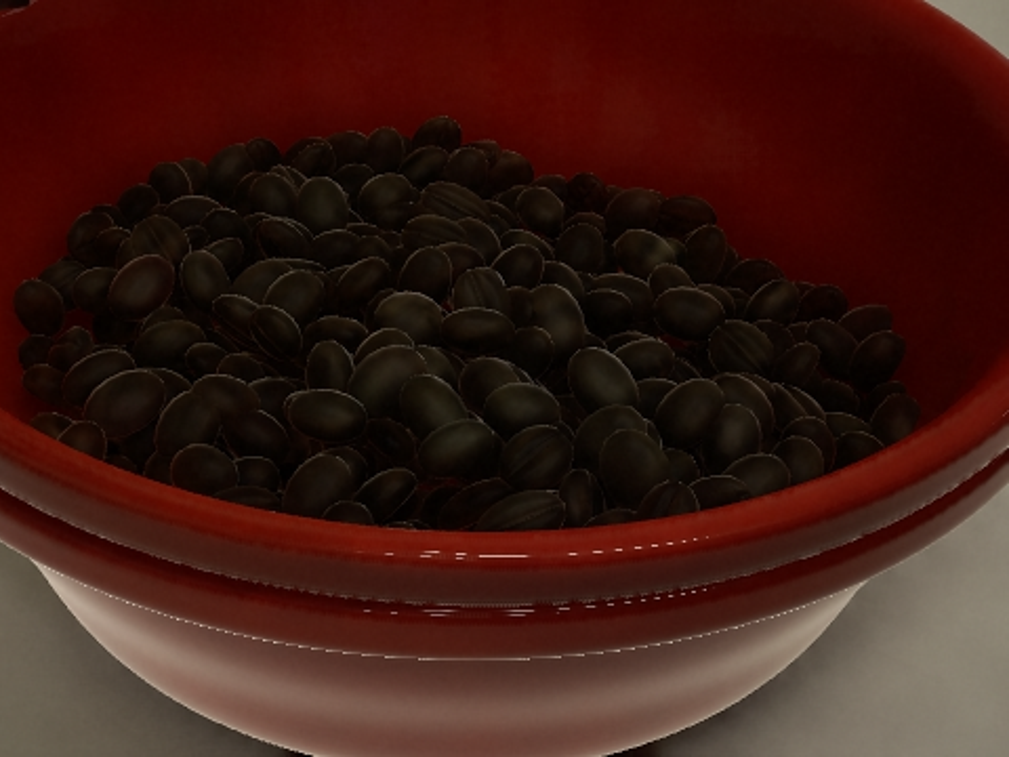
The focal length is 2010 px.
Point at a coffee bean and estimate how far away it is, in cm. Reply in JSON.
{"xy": [112, 411], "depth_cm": 26.3}
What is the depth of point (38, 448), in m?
0.211
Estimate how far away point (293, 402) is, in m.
0.254
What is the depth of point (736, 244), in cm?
31.6
